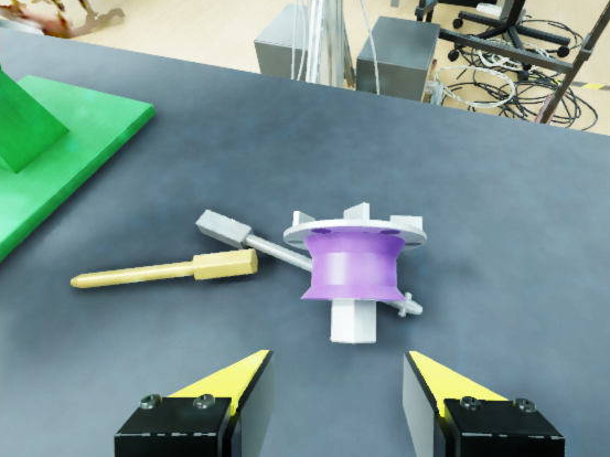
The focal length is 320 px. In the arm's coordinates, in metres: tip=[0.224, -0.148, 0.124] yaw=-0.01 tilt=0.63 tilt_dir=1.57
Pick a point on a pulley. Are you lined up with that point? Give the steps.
Pulley: pixel (363, 247)
Where the gripper would land if lowered straight down: (341, 396)
Gap right in the image ≈ 0.009 m
Gap up in the image ≈ 0.052 m
Image right, in the arm's axes = (cos(yaw), sin(yaw)) = (cos(-0.01), sin(-0.01)) = (1.000, -0.010)
Image up, in the arm's axes = (-sin(yaw), cos(yaw)) = (0.010, 1.000)
Move = gap right × image right + gap up × image up = 0.009 × (1.000, -0.010) + 0.052 × (0.010, 1.000) = (0.010, 0.052) m
Goal = tip + move = (0.224, -0.148) + (0.010, 0.052) = (0.234, -0.096) m
Distance to move = √(0.010² + 0.052²) = 0.053 m
Lined up (within 0.02 m)? 0.053 ≥ 0.02, so no
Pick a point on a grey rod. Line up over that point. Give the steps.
Grey rod: pixel (216, 226)
Where the gripper would land if lowered straight down: (341, 396)
Gap right in the image ≈ -0.078 m
Gap up in the image ≈ 0.089 m
Image right, in the arm's axes = (cos(yaw), sin(yaw)) = (cos(-0.01), sin(-0.01)) = (1.000, -0.010)
Image up, in the arm's axes = (-sin(yaw), cos(yaw)) = (0.010, 1.000)
Move = gap right × image right + gap up × image up = -0.078 × (1.000, -0.010) + 0.089 × (0.010, 1.000) = (-0.077, 0.090) m
Goal = tip + move = (0.224, -0.148) + (-0.077, 0.090) = (0.147, -0.058) m
Distance to move = √((-0.077)² + 0.090²) = 0.118 m
Already lined up (within 0.02 m)? 0.118 ≥ 0.02, so no
